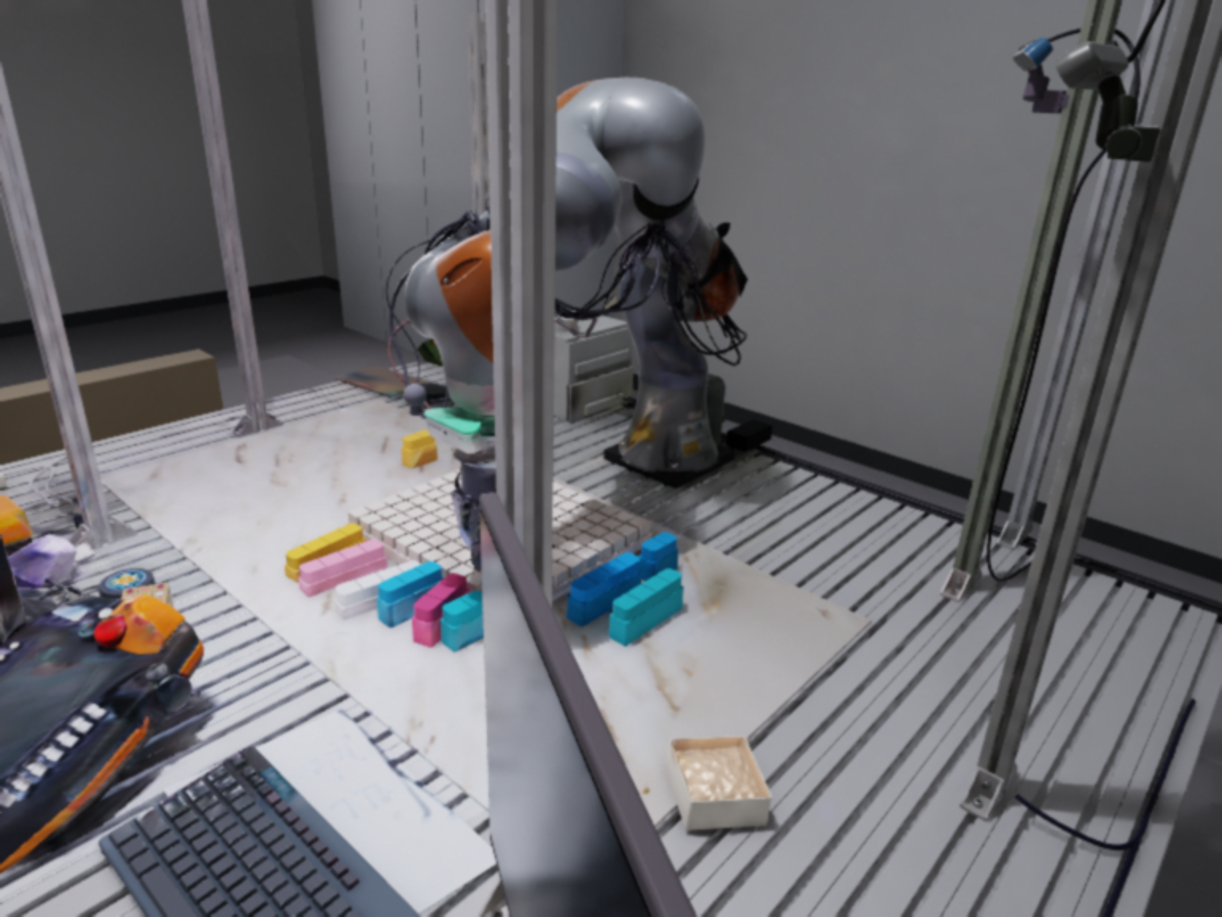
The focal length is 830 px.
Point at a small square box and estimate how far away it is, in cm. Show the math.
Pixel: (707, 772)
Edge pixels: (671, 785), (763, 779)
Size in the image = sqrt((763 - 671)**2 + (785 - 779)**2) = 92 px
Actual size ~ 9.7 cm
Distance = focal length * actual size / size in the image = 830 * 9.7 / 92 = 87.5 cm
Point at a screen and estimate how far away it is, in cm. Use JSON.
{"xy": [584, 855], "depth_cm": 36.8}
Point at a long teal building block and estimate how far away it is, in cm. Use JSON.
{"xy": [642, 602], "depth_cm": 111.9}
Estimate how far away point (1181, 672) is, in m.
1.121
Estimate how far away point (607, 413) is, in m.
1.914
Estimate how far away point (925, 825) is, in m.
0.871
